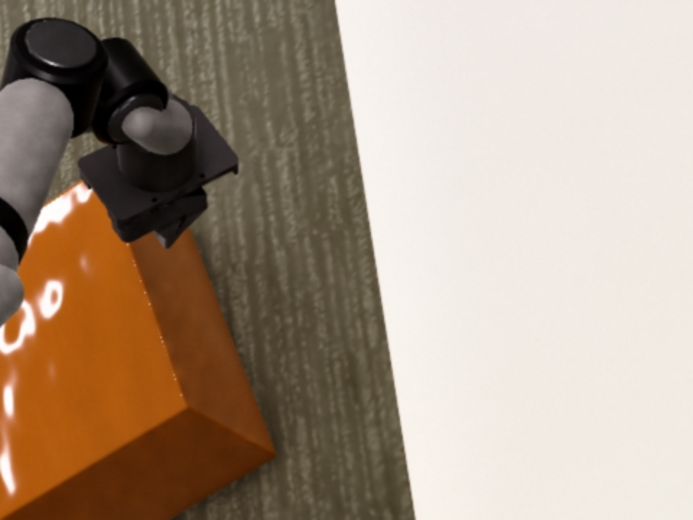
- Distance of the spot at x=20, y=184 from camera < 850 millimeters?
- no
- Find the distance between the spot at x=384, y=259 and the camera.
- 727 millimeters, roughly.
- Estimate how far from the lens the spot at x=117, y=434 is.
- Close to 1587 millimeters.
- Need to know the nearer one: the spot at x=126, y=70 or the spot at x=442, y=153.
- The spot at x=442, y=153 is closer.
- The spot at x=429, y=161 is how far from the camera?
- It's about 733 millimeters away.
